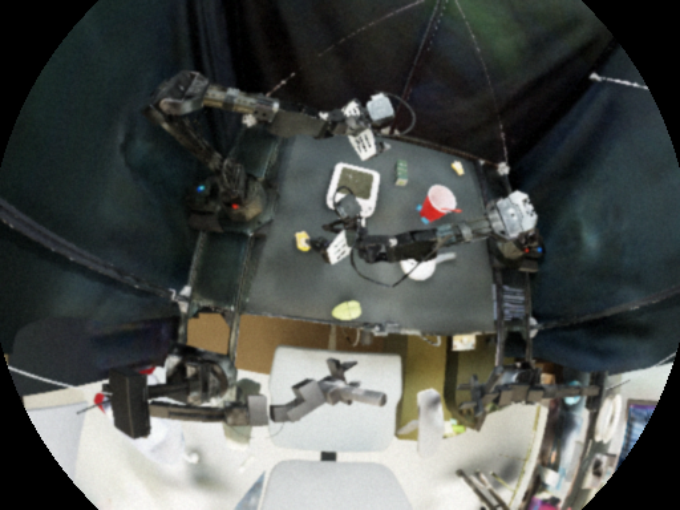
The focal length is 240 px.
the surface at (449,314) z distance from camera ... 69.6 cm
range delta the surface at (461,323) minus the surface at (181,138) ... 30.4 cm
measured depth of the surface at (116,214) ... 30.2 cm
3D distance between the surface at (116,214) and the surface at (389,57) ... 83.6 cm
